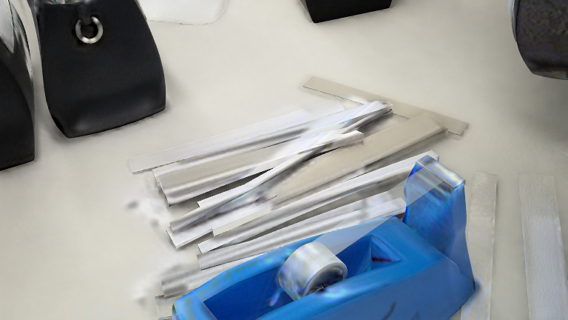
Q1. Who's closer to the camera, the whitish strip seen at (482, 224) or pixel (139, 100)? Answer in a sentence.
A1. Of the whitish strip seen at (482, 224) and pixel (139, 100), the camera is closer to the whitish strip seen at (482, 224).

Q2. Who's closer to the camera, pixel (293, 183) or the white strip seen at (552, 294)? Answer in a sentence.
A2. Of pixel (293, 183) and the white strip seen at (552, 294), the camera is closer to the white strip seen at (552, 294).

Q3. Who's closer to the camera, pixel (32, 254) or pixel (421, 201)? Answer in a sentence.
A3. Of pixel (32, 254) and pixel (421, 201), the camera is closer to pixel (421, 201).

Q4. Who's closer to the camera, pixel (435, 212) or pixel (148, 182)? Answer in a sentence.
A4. Of pixel (435, 212) and pixel (148, 182), the camera is closer to pixel (435, 212).

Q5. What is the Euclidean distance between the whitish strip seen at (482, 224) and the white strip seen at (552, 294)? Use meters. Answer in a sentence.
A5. The direct distance between the whitish strip seen at (482, 224) and the white strip seen at (552, 294) works out to 0.080 metres.

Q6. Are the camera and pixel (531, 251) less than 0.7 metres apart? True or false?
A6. True

